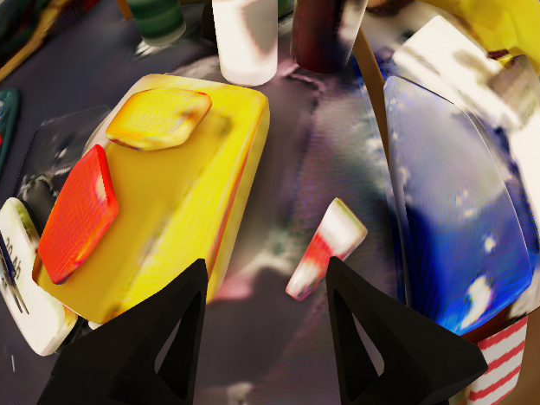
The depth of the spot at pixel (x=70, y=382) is 3.1 cm.
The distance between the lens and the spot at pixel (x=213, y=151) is 15.4 cm.
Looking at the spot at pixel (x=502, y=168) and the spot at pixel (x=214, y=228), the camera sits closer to the spot at pixel (x=214, y=228).
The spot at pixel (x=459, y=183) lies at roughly 20.4 cm from the camera.
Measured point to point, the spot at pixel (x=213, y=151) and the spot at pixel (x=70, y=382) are 14.2 cm apart.
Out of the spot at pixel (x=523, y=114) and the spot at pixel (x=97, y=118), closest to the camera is the spot at pixel (x=97, y=118).
